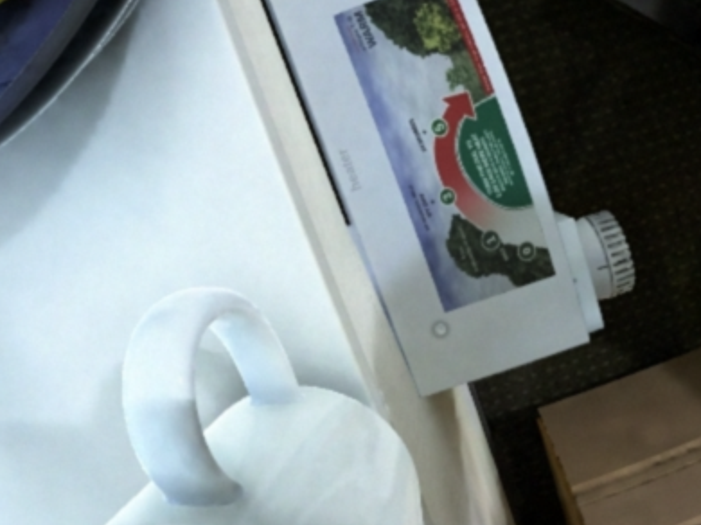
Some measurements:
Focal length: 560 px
Length of the straight line joining point [205, 464] and point [126, 218]?
(1) 0.122 m
(2) 0.061 m
(3) 0.244 m
(4) 0.489 m
Answer: (1) 0.122 m
Which of these is closer to the viewer: point [126, 218] or point [529, 250]?
(1) point [126, 218]
(2) point [529, 250]
Answer: (1) point [126, 218]
Could you estimate how far point [44, 27] is from the camera?
(1) 0.175 m
(2) 0.121 m
Answer: (1) 0.175 m
Guess how far point [180, 308] is from the lens.
(1) 0.051 m
(2) 0.073 m
(3) 0.106 m
(4) 0.035 m
Answer: (3) 0.106 m
Compute the depth of point [500, 293] in camera coordinates.
(1) 0.344 m
(2) 0.726 m
(3) 0.500 m
Answer: (1) 0.344 m
Point [205, 464] is how far from the camera?
(1) 0.097 m
(2) 0.066 m
Answer: (1) 0.097 m
How far does the camera sit from point [644, 311]?
(1) 0.495 m
(2) 0.148 m
(3) 0.270 m
(4) 0.905 m
Answer: (4) 0.905 m
